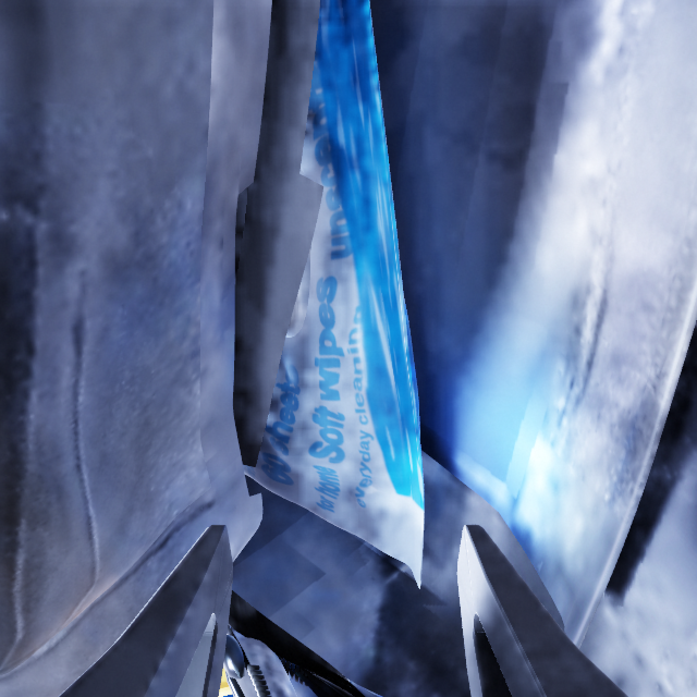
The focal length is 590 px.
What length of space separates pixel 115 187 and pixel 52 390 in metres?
0.031

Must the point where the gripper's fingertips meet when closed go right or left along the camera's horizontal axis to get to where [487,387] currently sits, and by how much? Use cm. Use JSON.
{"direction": "right", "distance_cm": 4.3}

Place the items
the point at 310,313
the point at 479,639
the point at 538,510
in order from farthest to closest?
the point at 310,313 > the point at 538,510 > the point at 479,639

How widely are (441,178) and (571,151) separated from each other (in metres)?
0.047

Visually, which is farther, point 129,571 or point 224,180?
point 129,571

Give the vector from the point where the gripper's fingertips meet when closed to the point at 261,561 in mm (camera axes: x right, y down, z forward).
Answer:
(-37, 54, 143)

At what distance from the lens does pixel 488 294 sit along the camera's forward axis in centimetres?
17.4

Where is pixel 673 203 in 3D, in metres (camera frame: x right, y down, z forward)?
(0.064, -0.029, 0.116)

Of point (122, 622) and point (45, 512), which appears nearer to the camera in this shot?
point (45, 512)

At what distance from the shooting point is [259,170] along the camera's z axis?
0.135m

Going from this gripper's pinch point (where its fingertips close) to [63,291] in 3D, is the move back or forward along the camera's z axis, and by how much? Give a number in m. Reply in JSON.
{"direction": "back", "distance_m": 0.034}

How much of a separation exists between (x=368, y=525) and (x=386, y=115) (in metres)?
0.146

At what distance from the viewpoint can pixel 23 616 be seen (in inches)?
4.11

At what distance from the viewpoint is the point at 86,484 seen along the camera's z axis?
0.102 m

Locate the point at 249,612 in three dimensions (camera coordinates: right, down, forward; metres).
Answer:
(-0.031, 0.082, 0.184)

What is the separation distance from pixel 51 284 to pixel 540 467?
5.34 inches

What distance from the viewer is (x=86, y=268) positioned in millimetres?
81

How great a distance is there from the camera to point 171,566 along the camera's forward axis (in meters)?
0.143

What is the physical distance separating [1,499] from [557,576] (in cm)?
13.8

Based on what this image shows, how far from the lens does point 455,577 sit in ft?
0.717

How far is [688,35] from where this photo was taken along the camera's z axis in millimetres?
109

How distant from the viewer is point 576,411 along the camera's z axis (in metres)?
0.151

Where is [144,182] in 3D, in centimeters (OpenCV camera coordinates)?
(-2.9, -2.4, 8.4)

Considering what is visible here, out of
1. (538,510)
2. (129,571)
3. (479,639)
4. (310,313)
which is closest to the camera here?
(479,639)

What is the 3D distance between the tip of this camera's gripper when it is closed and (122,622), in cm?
5.9

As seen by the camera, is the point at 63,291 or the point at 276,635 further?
the point at 276,635

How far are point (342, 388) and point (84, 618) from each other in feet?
0.331
